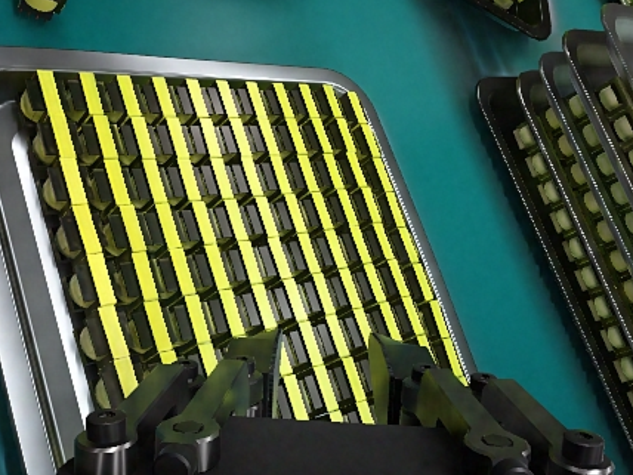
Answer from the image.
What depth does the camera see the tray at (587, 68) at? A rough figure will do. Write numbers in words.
fifty-six centimetres
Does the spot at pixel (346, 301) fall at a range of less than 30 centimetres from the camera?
no
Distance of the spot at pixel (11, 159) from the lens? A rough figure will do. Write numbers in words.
thirty-four centimetres
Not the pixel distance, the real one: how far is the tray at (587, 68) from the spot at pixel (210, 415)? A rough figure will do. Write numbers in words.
fifty-two centimetres
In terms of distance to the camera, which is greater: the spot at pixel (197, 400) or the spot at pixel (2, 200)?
the spot at pixel (2, 200)
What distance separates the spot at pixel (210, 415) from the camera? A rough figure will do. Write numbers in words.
thirteen centimetres
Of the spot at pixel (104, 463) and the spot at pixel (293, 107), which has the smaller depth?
the spot at pixel (104, 463)
